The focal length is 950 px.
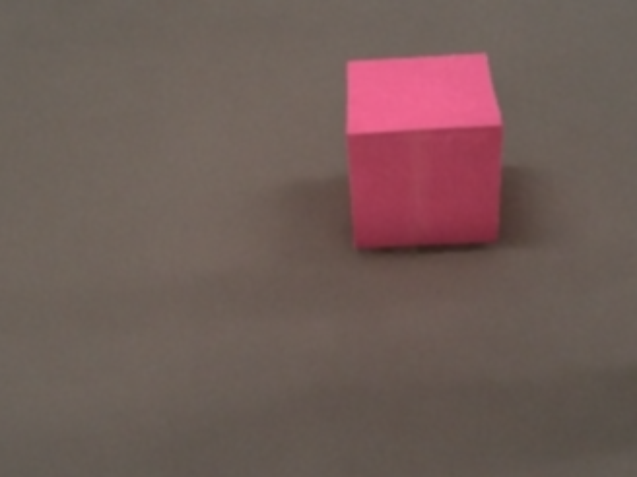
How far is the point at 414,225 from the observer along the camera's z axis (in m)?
0.401

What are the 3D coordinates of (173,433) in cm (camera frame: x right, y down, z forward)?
(-5.1, 6.9, 33.7)

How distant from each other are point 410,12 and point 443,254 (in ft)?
0.783

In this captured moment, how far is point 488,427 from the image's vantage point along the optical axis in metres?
0.328

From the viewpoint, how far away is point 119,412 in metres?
0.347

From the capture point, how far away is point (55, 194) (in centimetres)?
46.1

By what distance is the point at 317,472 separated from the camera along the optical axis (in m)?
0.319

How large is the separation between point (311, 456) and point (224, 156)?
0.196 meters

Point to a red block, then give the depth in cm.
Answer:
[402,132], 37.2 cm

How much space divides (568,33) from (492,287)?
0.756 feet

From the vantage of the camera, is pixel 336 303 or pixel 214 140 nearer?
pixel 336 303

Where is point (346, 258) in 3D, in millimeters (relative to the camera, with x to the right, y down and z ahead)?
(12, 9, 405)

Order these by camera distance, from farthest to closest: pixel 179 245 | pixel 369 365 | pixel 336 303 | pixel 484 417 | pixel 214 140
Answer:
pixel 214 140, pixel 179 245, pixel 336 303, pixel 369 365, pixel 484 417

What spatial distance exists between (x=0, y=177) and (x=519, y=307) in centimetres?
26.6

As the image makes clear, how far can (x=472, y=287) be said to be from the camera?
38.5 cm

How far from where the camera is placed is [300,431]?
13.13 inches

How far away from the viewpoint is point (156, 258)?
1.364 feet

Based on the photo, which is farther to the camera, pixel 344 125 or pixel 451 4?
pixel 451 4
